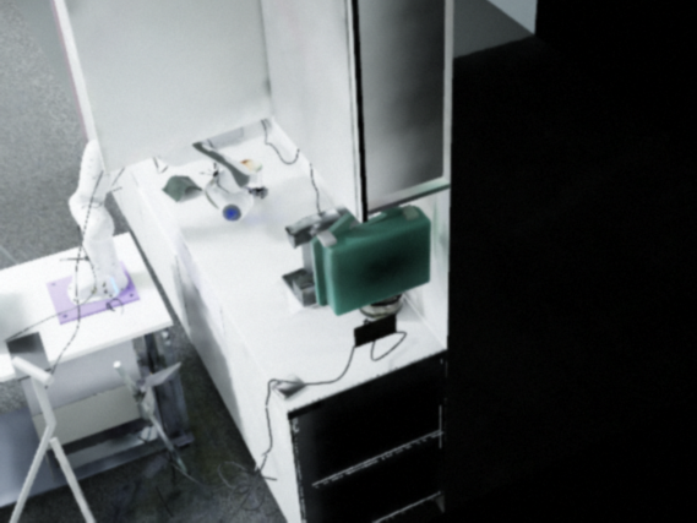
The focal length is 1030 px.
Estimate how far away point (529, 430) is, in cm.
430.1
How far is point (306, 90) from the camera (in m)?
2.976
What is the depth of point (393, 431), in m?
3.549
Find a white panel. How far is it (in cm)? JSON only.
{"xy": [147, 59], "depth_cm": 299.6}
